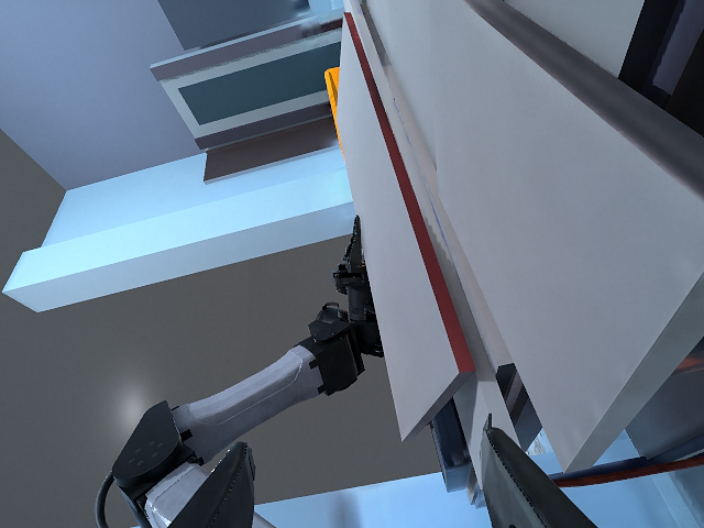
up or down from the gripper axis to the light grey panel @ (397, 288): down
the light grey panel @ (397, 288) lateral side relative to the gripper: right
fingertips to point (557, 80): 110mm
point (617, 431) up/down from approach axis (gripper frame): 32mm down
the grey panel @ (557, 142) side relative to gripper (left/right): right
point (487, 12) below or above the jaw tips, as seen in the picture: above
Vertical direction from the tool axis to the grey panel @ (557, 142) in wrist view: up
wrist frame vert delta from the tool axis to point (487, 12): 103mm up
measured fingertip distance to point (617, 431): 102mm
